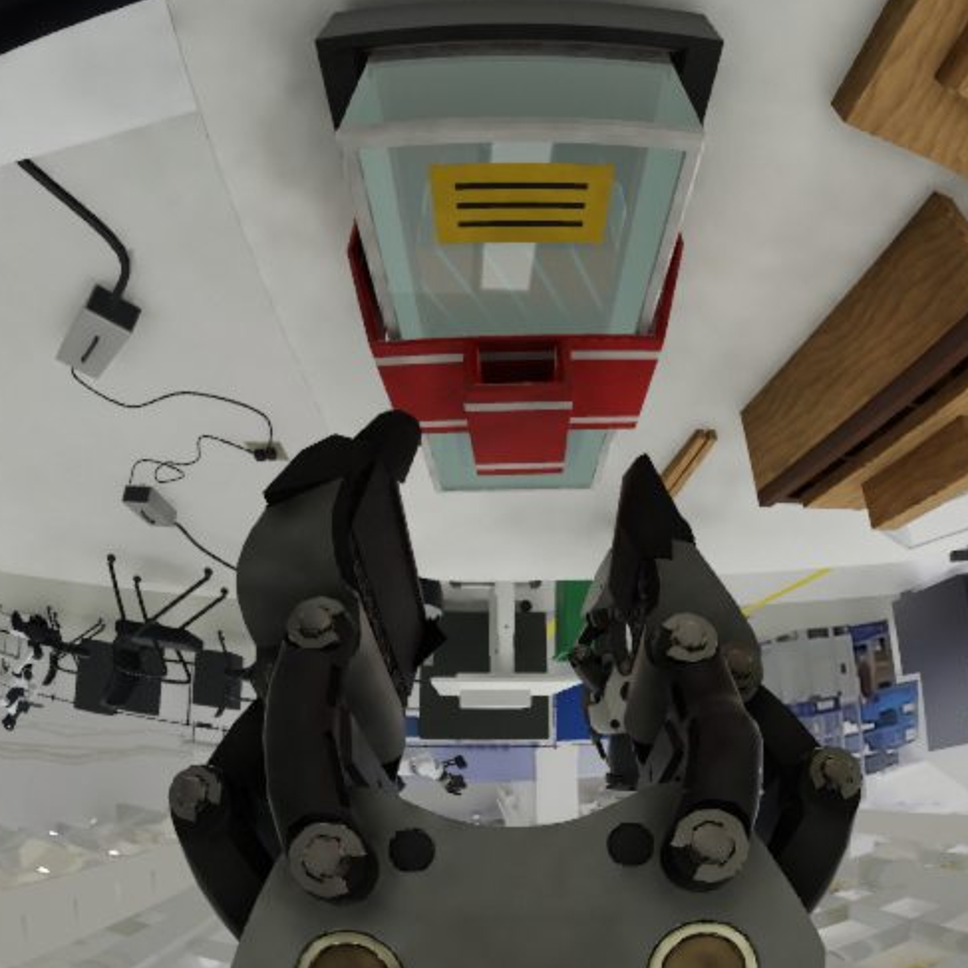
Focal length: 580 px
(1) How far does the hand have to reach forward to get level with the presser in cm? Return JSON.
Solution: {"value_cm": 2.2}
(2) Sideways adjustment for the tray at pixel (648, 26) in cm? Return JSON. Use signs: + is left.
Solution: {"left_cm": -2.6}
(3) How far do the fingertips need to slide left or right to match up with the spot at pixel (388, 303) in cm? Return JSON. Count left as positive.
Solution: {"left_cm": 2.6}
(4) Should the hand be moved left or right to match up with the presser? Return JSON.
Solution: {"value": "right"}
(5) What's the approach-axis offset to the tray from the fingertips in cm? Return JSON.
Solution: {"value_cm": 2.2}
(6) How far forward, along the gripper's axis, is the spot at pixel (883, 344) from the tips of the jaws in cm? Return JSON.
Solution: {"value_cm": 4.6}
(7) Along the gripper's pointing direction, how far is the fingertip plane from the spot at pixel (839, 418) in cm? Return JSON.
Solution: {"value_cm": 4.9}
